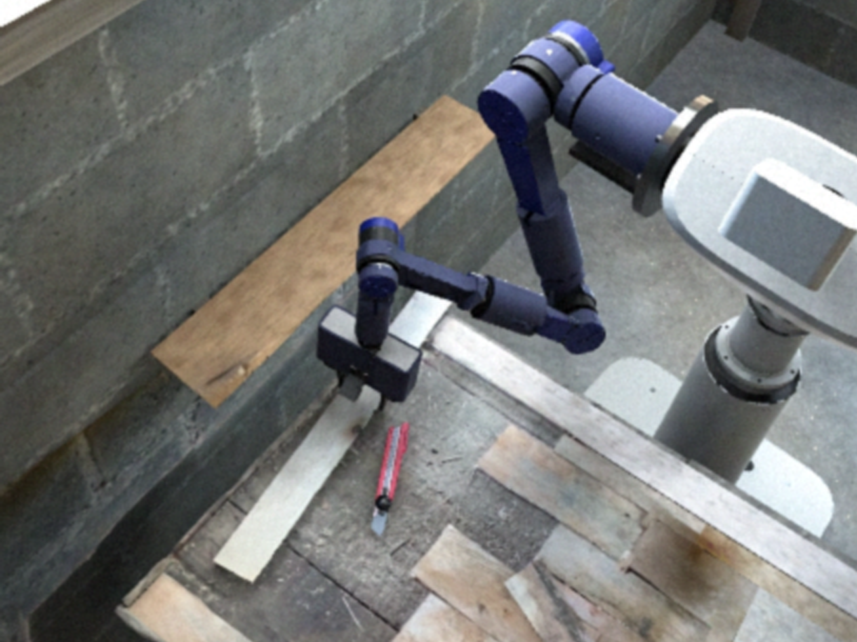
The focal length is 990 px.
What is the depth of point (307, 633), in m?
1.309
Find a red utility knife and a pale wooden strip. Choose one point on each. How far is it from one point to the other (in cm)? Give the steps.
Red utility knife: at (397, 441), depth ≈ 149.2 cm
Pale wooden strip: at (324, 435), depth ≈ 146.2 cm
Gap in the image plane ≈ 10.5 cm
Depth gap = 149.2 − 146.2 = 3.0 cm
Total distance = √(gap in the image plane² + depth gap²) = √(10.5² + 3.0²) = 10.9 cm
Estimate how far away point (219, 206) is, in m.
1.408
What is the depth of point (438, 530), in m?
1.420
